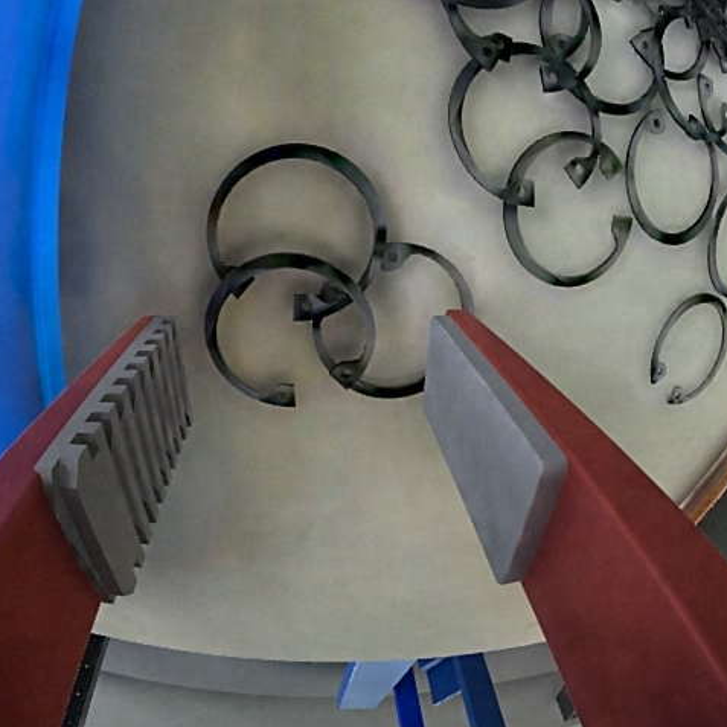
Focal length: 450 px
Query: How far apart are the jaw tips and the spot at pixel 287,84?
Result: 53 millimetres
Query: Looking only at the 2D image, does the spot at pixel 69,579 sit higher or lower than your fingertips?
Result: Lower
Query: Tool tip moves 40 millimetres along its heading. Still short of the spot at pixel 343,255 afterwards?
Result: No
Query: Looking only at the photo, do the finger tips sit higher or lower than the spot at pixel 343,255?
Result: Lower
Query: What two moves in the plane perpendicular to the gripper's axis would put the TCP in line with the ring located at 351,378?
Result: 10 millimetres right, 11 millimetres down
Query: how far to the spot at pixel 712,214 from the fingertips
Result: 115 millimetres
